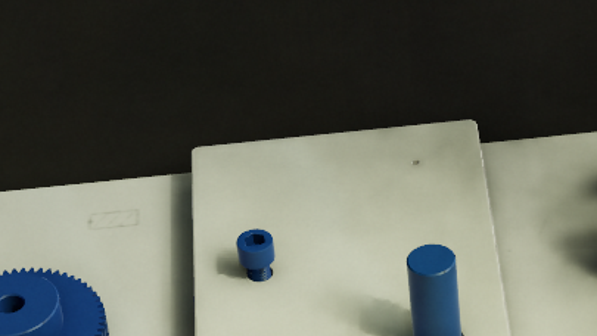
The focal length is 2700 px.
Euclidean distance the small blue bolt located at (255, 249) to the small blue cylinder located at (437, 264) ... 7.6 centimeters.
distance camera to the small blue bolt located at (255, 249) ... 92.0 centimeters.
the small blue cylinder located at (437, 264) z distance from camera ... 87.3 centimeters.
